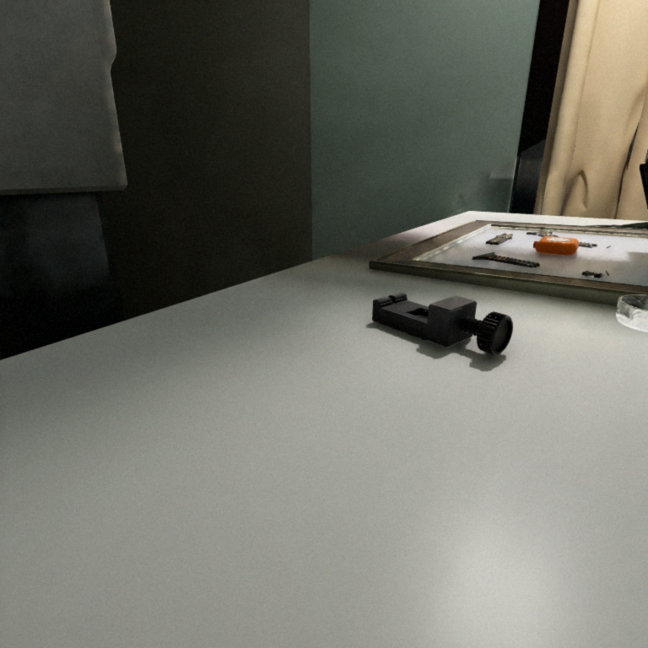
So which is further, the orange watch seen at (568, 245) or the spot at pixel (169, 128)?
spot at pixel (169, 128)
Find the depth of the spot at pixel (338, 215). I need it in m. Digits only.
1.049
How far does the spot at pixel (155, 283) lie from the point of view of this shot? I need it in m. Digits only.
1.549
